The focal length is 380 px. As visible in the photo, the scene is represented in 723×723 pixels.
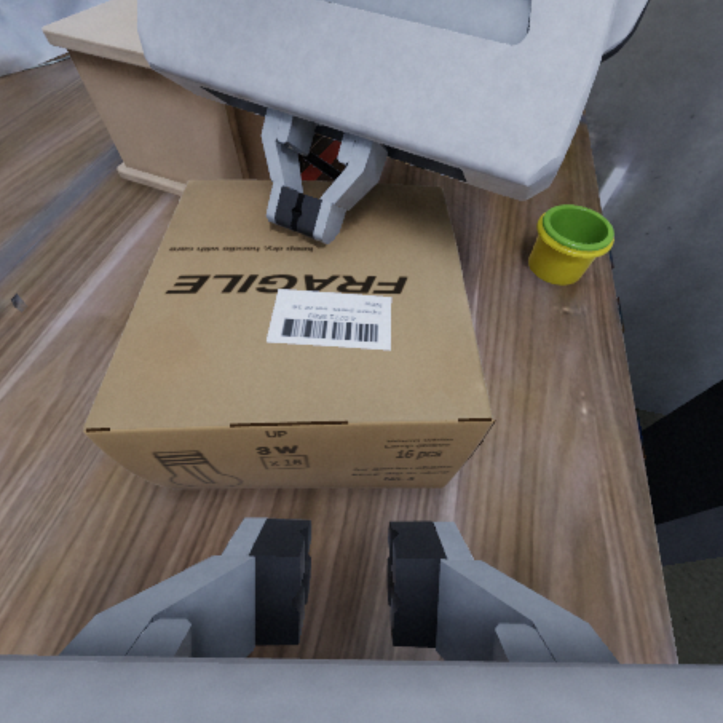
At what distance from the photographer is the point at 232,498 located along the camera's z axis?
0.678 ft

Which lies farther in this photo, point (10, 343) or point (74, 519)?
point (10, 343)

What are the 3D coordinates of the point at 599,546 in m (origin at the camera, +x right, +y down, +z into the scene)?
(0.125, 0.097, 0.196)

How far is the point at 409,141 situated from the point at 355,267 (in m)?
0.056

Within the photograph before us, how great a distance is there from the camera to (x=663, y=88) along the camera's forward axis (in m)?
0.590

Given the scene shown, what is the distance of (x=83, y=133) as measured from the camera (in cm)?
41.5

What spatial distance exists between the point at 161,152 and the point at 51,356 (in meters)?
0.194

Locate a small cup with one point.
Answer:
(589, 225)

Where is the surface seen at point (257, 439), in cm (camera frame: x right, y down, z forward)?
(-3.9, 3.0, 14.5)

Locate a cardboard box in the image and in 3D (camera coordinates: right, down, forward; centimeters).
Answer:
(241, 299), at (-5.2, -2.7, 16.9)

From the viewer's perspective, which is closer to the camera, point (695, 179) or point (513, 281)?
point (513, 281)

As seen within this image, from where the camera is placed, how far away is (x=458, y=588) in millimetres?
65

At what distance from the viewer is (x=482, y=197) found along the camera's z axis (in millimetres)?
367

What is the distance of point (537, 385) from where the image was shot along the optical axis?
0.251 m

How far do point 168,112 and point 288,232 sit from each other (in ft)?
0.638

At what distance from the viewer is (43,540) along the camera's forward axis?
0.194 meters

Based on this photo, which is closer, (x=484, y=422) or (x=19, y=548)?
(x=484, y=422)

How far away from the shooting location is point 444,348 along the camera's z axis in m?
0.158

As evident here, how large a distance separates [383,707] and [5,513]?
0.847ft
